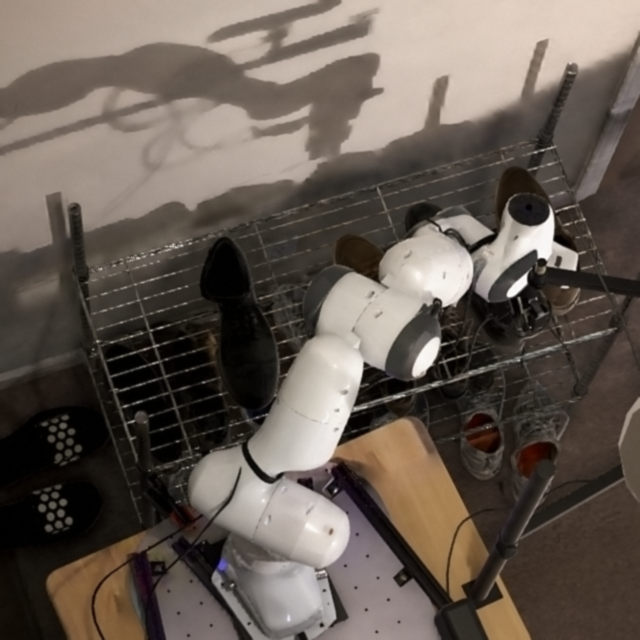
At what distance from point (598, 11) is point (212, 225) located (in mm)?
817

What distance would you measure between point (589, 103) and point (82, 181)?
1.059m

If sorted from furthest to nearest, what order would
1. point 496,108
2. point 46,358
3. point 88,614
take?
point 46,358
point 496,108
point 88,614

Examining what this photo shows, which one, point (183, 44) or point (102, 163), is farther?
point (102, 163)

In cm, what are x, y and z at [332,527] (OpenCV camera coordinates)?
(1.9, 30.8, 346.9)

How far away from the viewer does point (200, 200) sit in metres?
4.165

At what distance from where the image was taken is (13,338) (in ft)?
14.682

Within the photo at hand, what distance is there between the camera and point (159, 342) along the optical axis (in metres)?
4.746

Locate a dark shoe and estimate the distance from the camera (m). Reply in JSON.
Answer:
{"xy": [244, 341], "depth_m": 4.056}

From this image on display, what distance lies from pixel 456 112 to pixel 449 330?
501mm

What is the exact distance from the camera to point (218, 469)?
3.483m

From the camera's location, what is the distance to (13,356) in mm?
4571

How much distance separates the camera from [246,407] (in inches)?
160.23

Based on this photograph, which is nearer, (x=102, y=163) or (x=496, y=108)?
(x=102, y=163)

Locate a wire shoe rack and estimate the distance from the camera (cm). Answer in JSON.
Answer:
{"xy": [545, 132], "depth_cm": 427.0}

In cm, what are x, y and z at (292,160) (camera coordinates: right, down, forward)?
(-4.9, -28.3, 414.6)

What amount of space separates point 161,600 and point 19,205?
69.4cm

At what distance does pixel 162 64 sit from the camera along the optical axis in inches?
140.95

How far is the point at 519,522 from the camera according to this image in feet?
11.103

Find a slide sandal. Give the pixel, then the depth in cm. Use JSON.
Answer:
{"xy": [78, 426], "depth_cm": 462.8}
